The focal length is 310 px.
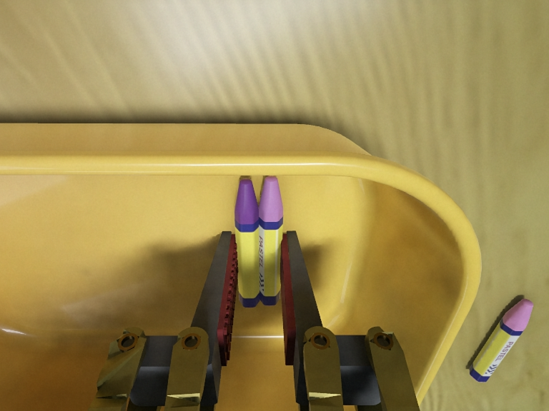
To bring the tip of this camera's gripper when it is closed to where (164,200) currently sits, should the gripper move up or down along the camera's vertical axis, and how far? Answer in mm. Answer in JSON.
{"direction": "up", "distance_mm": 26}

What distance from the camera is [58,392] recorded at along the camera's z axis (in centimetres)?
17.1

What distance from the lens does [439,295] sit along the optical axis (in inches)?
4.09

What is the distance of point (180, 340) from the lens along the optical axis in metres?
0.10

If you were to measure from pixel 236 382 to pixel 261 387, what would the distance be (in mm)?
15

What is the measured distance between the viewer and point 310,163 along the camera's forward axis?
69mm

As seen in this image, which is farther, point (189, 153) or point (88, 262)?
point (88, 262)

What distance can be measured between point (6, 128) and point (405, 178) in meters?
0.13

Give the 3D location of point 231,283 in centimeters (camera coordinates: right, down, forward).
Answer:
(-1.8, 3.2, 12.9)

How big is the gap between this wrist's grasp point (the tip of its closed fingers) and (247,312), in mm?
49

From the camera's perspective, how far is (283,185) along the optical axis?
14.2 cm

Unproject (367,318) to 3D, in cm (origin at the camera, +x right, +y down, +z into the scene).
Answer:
(4.7, 5.7, 15.9)

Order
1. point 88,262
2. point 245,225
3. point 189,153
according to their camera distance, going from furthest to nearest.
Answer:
point 88,262 → point 245,225 → point 189,153

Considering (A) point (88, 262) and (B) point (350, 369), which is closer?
(B) point (350, 369)

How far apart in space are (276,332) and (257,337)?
0.040 feet

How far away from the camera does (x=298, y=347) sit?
10.1 cm

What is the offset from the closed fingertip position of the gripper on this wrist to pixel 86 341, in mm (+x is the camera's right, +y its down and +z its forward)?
(-110, 61, 33)

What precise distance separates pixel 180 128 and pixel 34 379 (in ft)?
0.58

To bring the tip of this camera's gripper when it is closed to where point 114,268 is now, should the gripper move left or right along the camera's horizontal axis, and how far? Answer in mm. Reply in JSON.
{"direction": "left", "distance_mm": 78}

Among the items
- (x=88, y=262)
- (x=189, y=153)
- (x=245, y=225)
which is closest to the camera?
(x=189, y=153)

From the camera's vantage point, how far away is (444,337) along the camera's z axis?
0.339 feet

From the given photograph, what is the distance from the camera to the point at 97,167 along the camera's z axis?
0.221ft

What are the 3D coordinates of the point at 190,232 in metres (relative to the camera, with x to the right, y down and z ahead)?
(-0.042, 0.014, 0.154)

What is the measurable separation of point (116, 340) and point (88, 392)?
111 millimetres

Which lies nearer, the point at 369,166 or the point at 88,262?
the point at 369,166

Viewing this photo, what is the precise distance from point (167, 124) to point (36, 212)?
8.4 centimetres

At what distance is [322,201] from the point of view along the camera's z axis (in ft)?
0.48
